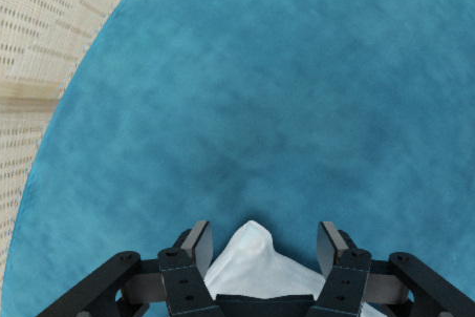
Query: Is point (283, 290) leftwards compared to the claw? (yes/no)
Result: No.
Query: How far does point (244, 256) sit from the gripper fingertips?
Result: 3.6 cm.
Query: how far forward must the claw go to be level with point (270, 291)
Result: 1.5 cm.
